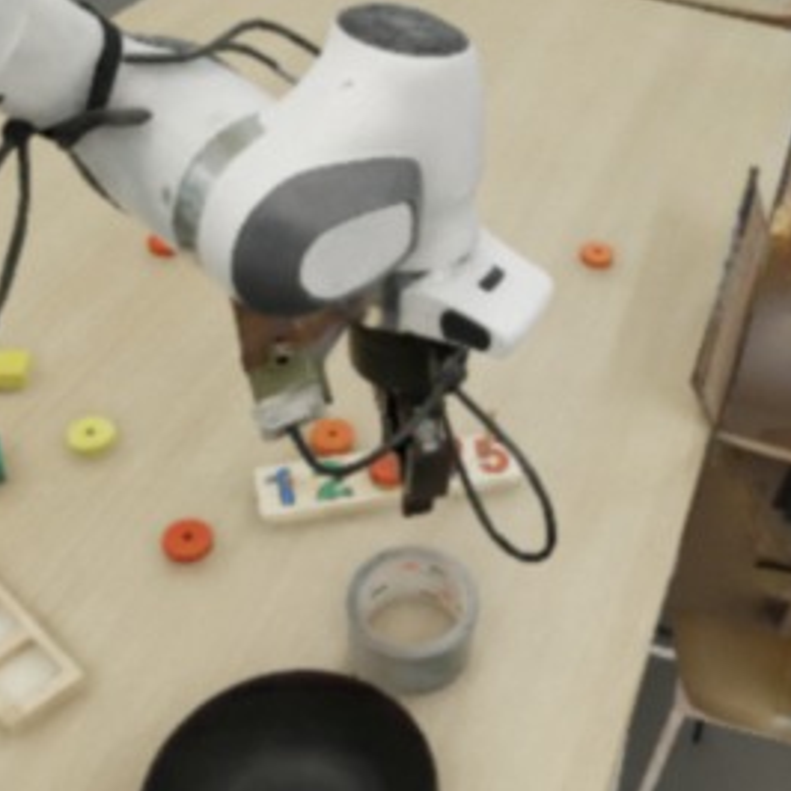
the grey tape roll located at [385, 667]_width	9.0 centimeters
